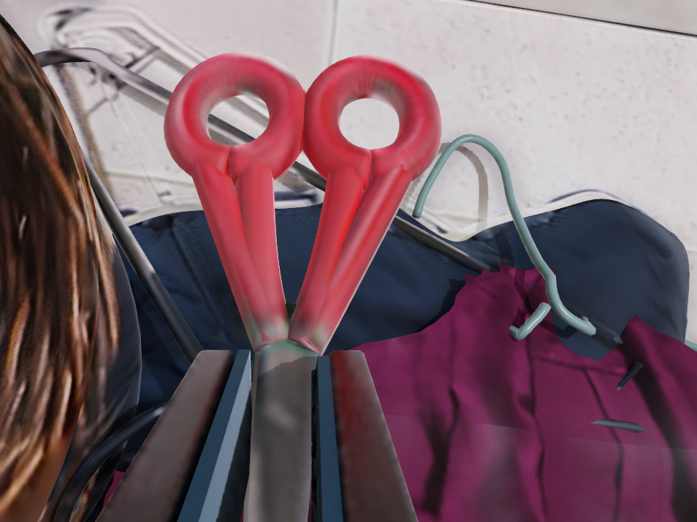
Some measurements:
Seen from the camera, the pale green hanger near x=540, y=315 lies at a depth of 27 centimetres.
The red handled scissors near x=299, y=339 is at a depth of 10 centimetres.
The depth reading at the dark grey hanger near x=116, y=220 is 26 centimetres.
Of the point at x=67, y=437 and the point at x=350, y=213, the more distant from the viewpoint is the point at x=67, y=437.
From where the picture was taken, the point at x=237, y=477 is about 8 centimetres away.
